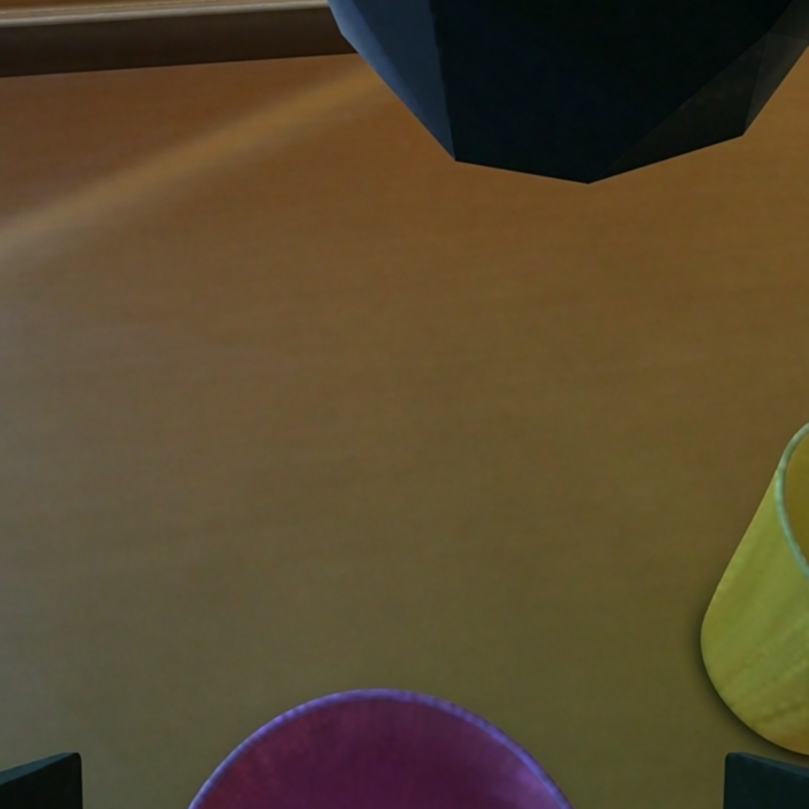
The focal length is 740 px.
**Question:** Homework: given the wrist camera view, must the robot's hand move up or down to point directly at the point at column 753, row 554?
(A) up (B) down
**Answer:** A

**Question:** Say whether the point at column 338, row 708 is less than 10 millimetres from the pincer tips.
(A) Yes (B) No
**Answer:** B

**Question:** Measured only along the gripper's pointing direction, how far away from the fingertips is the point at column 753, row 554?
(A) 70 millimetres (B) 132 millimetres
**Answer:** A

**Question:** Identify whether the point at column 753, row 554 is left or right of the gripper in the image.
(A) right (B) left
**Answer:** A

